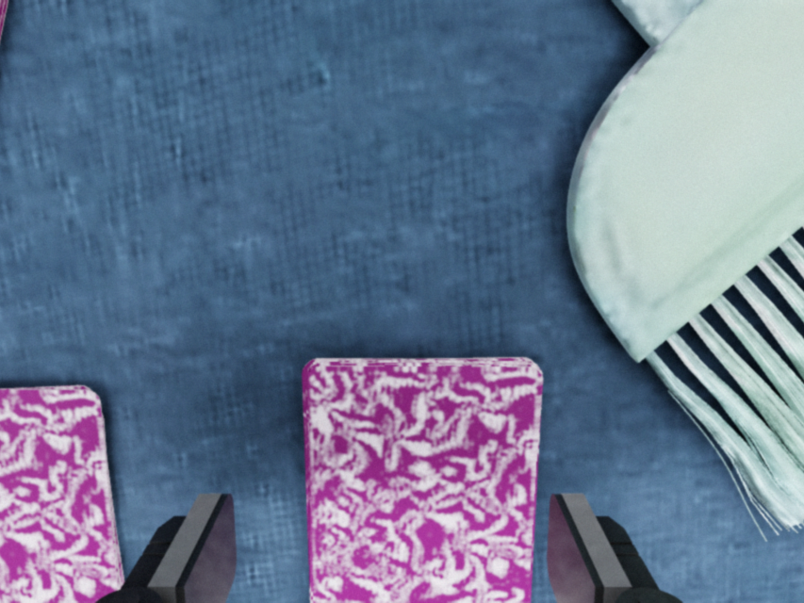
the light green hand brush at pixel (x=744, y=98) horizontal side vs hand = right
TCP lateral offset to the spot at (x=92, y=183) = left by 2.8 inches
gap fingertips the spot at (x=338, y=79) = 4.1 inches
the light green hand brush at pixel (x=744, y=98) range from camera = 6.1 inches
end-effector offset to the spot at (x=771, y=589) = right by 4.0 inches, down by 1.2 inches, forward by 0.8 inches
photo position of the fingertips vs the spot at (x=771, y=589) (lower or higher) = higher
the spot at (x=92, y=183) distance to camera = 6.6 inches
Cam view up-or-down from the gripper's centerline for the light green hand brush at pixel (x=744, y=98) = up
